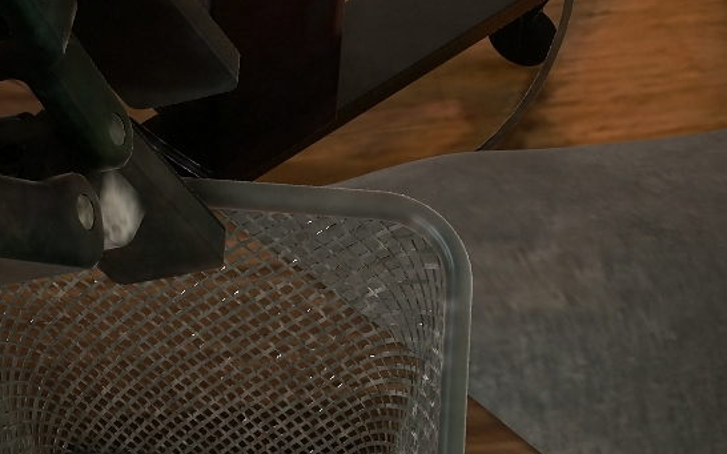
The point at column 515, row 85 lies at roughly 1715 mm from the camera.
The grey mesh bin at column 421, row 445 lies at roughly 392 mm from the camera.
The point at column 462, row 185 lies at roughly 1140 mm from the camera.
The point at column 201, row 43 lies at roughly 373 mm from the camera.
